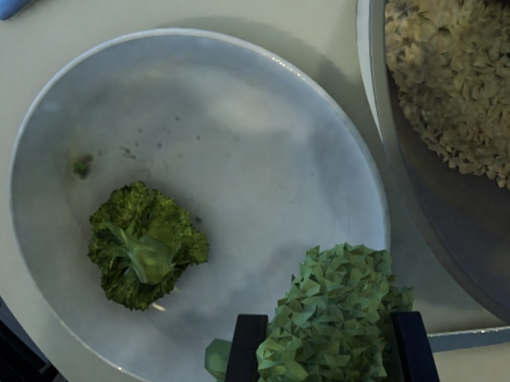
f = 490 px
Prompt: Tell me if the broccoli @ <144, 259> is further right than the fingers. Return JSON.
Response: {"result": false}

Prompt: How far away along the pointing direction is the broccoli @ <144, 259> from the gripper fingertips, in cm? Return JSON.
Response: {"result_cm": 8.2}

